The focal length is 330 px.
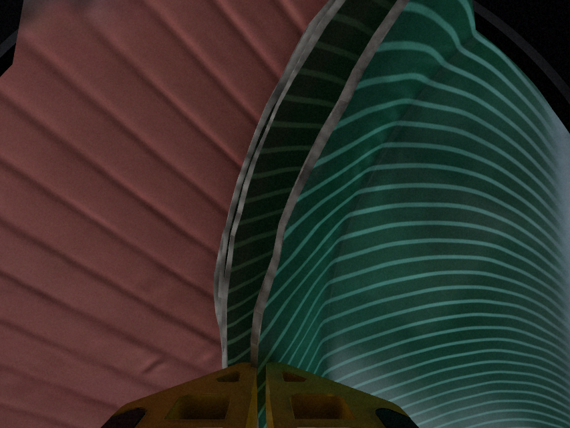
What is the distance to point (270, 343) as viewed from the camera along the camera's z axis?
8.7 centimetres

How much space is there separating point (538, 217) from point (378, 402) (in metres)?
0.119

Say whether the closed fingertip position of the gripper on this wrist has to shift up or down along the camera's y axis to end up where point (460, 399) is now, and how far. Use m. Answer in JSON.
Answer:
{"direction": "down", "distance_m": 0.042}

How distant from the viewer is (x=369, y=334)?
13.1 cm

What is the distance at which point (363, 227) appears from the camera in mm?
116

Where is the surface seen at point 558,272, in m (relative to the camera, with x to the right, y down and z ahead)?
(0.124, 0.027, 0.156)

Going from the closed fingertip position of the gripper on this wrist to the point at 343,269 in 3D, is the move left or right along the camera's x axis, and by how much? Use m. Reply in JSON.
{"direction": "right", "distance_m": 0.027}

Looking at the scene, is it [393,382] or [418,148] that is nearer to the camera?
[418,148]

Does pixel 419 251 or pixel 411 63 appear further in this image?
pixel 419 251

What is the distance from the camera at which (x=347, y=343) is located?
129mm

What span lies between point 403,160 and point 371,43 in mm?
49

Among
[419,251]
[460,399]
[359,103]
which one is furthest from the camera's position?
[460,399]

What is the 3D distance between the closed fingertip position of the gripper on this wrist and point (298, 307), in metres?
0.022

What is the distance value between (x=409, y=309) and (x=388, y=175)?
0.189 feet

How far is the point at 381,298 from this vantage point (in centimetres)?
12.7

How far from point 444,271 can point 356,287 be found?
3.9 centimetres

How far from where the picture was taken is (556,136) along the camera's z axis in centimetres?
13.2

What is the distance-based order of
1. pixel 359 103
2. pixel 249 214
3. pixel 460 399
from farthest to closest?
pixel 460 399, pixel 249 214, pixel 359 103

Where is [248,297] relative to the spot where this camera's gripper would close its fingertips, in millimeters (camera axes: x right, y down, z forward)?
(-6, -18, 21)

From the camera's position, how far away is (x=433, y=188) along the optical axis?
120mm

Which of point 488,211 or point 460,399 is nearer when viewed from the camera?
point 488,211

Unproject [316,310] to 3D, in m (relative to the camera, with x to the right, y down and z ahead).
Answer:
(0.011, 0.033, 0.113)

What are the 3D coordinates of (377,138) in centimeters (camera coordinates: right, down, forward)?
(2.8, -2.3, 10.0)

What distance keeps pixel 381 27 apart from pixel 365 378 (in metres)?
0.128

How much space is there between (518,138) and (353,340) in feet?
0.320

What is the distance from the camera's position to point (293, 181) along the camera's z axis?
11.4cm

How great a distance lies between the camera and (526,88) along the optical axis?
0.396ft
